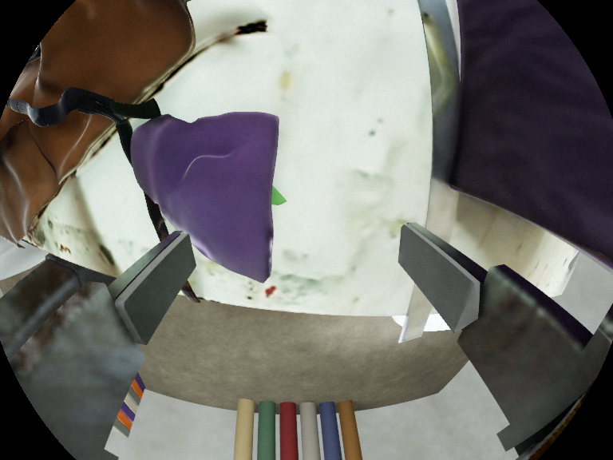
- Give the depth of the metal ruler @ (440, 172) relative to the camera. Measure in m.
- 0.158 metres
- How far into the scene is the purple fabric scrap @ (196, 196), counting from the camera? Measure in m.
- 0.127 metres
- Tell me the distance from the viewpoint to the black cord @ (100, 110). Measure in m.
- 0.084 metres
